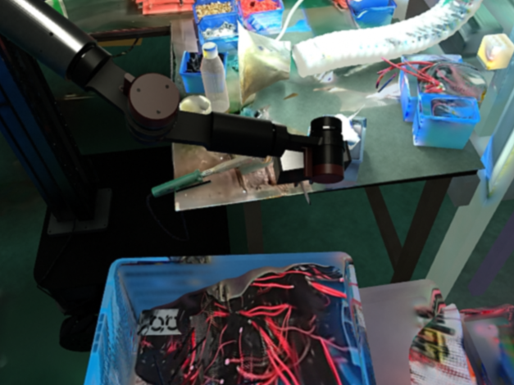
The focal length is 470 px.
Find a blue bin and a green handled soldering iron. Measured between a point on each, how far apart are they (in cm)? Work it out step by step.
Blue bin: pixel (430, 118), depth ~ 105.6 cm
Green handled soldering iron: pixel (179, 183), depth ~ 105.2 cm
Difference across the image ~ 58.0 cm
Depth difference = 105.6 - 105.2 = 0.4 cm
Distance = sqrt(difference across the image**2 + depth difference**2) = sqrt(58.0**2 + 0.4**2) = 58.0 cm
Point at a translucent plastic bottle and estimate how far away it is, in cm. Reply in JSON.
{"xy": [219, 84], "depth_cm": 116.1}
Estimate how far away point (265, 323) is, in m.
1.092
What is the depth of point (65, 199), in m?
1.419
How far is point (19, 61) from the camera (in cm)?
111.0
